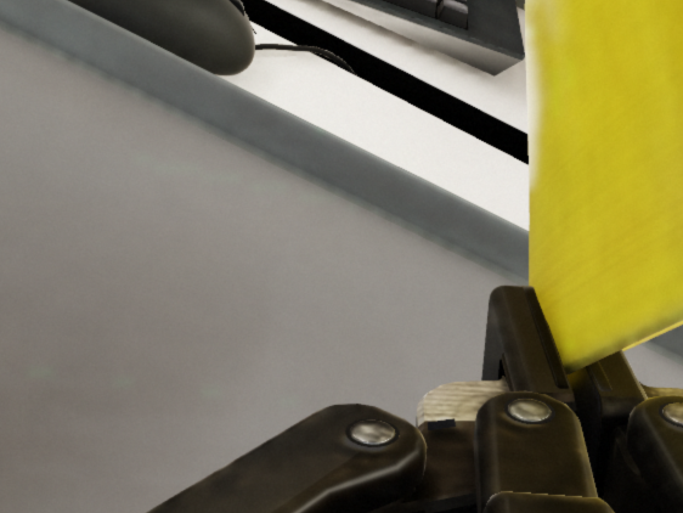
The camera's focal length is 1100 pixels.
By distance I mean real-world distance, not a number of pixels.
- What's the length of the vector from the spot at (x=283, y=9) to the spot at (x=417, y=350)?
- Close to 264 millimetres.
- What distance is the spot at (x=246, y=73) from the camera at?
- The spot at (x=246, y=73) sits about 566 millimetres away.
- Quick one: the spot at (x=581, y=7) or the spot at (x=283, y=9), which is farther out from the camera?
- The more distant is the spot at (x=283, y=9).
